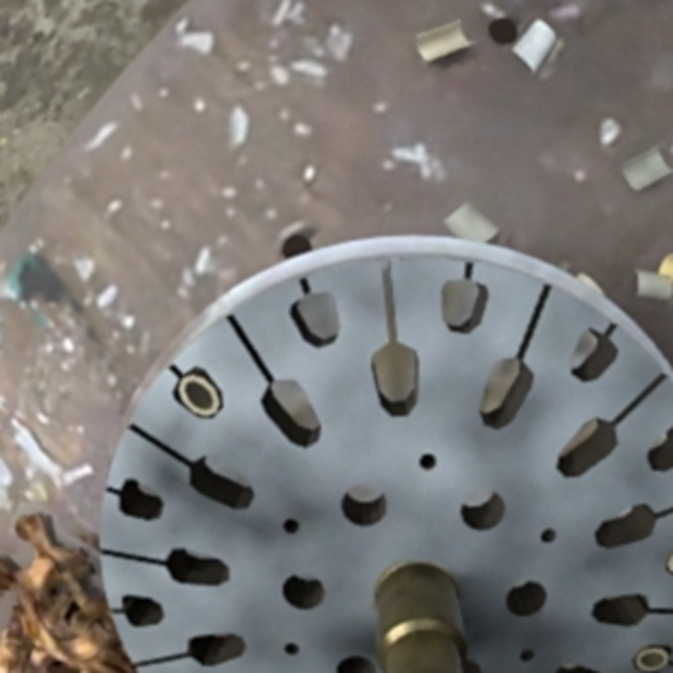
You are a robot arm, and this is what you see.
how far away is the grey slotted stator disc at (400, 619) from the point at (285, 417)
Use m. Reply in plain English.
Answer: Estimated: 0.04 m.
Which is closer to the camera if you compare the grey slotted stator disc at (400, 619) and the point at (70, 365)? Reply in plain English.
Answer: The grey slotted stator disc at (400, 619) is in front.
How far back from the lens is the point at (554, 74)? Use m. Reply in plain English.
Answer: 0.19 m.
